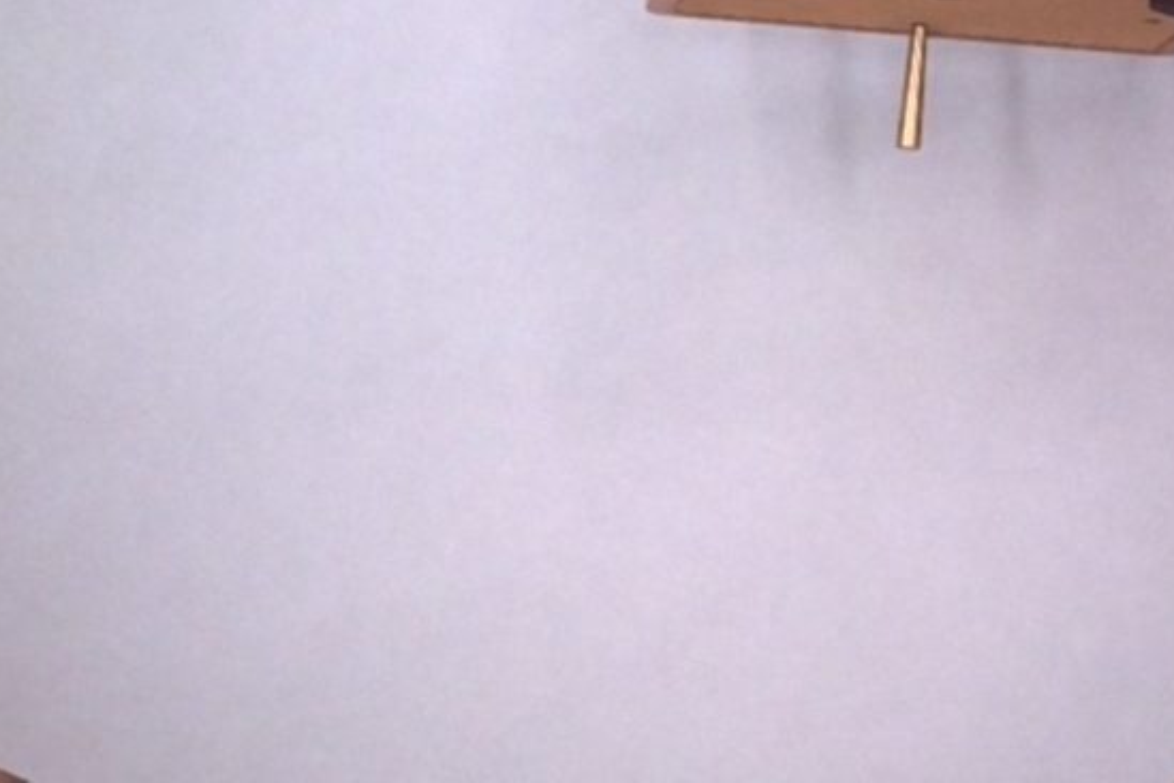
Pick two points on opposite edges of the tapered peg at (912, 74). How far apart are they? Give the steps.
Physical size: about 4.0 cm
Endpoints: (908, 151), (915, 25)
Apparent size = sqrt((915 - 908)^2 + (151 - 25)^2) = 126 px
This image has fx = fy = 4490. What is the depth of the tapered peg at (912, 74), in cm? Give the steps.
Distance = focal length * physical size / apparent size = 4490 * 4.0 / 126 = 142.5 cm
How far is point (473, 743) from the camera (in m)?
1.47
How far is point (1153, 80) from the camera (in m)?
1.47
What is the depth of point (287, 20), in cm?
148.2
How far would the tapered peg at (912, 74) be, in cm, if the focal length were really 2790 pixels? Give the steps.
Distance = focal length * physical size / apparent size = 2790 * 4.0 / 126 = 88.6 cm
